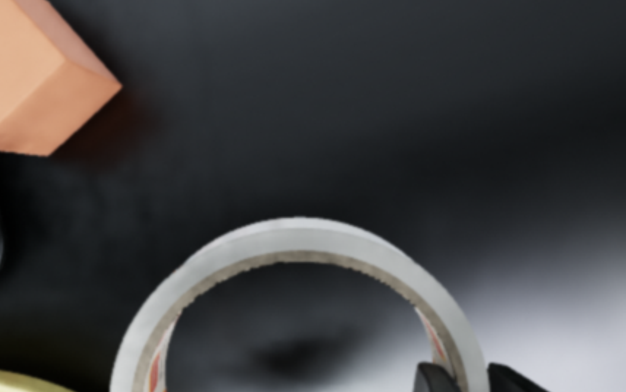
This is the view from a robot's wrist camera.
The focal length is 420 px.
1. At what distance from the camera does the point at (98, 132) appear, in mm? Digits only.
137
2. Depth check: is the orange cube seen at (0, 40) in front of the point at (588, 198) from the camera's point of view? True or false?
True
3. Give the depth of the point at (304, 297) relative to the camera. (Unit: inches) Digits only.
5.7
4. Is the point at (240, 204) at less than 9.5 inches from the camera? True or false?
True
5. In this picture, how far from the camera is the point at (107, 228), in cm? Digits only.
13.9
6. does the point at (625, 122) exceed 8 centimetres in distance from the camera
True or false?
True
